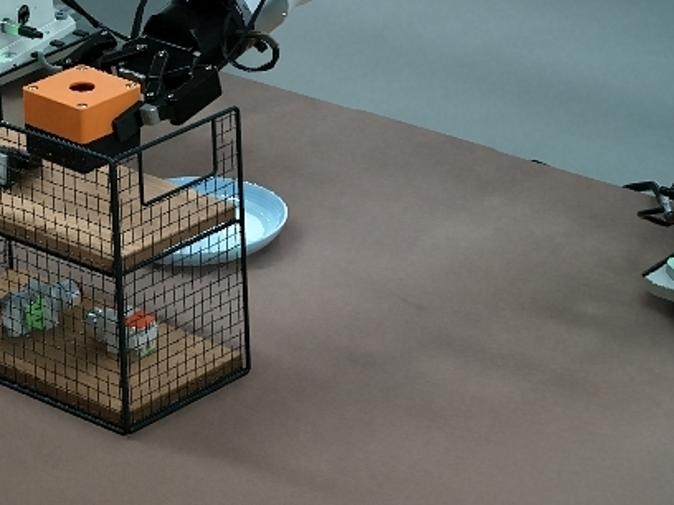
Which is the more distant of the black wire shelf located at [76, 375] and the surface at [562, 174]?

the surface at [562, 174]

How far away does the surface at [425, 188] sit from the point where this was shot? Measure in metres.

approximately 2.8 m

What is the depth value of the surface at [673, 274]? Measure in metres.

approximately 2.5 m

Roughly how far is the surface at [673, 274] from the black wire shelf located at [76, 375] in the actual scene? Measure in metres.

approximately 0.6 m

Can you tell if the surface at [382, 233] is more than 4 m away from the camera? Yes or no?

no

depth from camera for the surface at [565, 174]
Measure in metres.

approximately 2.8 m

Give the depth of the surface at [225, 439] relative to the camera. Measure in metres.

approximately 2.3 m

